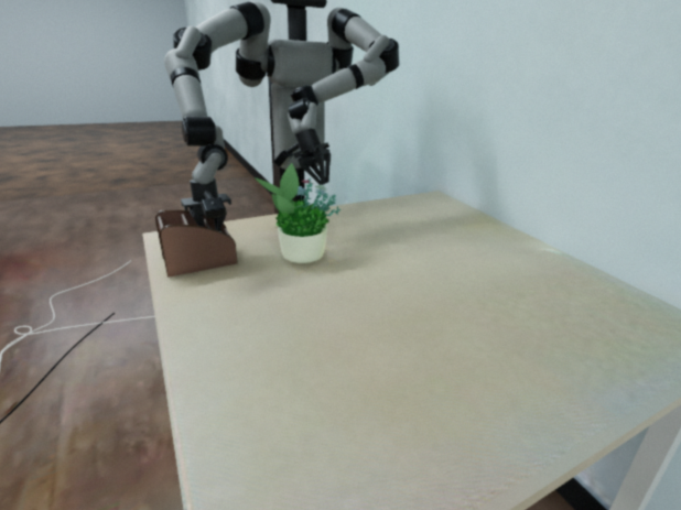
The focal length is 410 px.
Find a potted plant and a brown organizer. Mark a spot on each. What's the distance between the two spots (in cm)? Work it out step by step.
Potted plant: pixel (293, 225), depth ≈ 97.2 cm
Brown organizer: pixel (183, 234), depth ≈ 91.3 cm
Gap across the image ≈ 23.4 cm
Depth gap = 97.2 - 91.3 = 5.9 cm
Total distance = sqrt(gap across the image^2 + depth gap^2) = sqrt(23.4^2 + 5.9^2) = 24.1 cm
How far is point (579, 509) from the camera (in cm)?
125.7
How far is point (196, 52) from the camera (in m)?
1.008
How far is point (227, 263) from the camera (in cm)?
99.4
